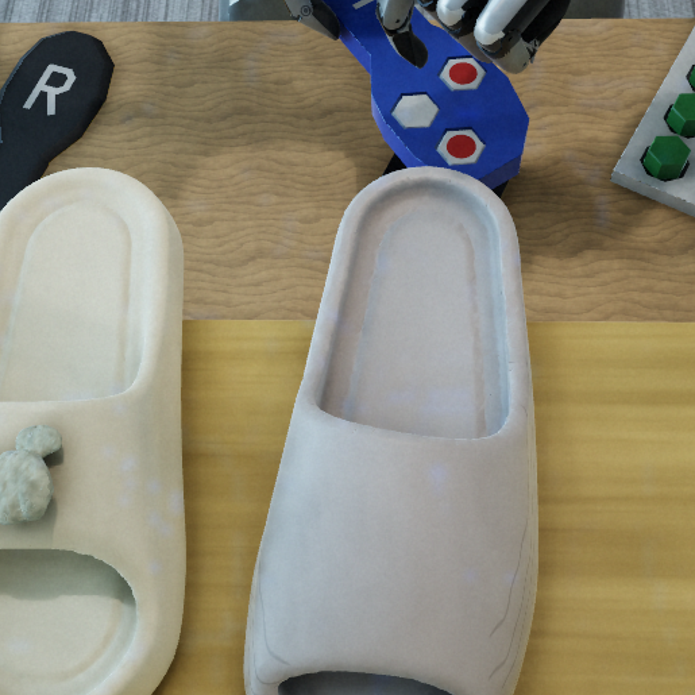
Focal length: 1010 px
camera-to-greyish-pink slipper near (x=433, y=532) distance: 0.35 m.
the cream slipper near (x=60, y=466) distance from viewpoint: 0.36 m.
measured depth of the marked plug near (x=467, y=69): 0.53 m.
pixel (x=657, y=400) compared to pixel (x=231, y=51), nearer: Pixel (x=657, y=400).
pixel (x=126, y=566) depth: 0.37 m.
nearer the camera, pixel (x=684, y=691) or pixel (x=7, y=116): Pixel (x=684, y=691).
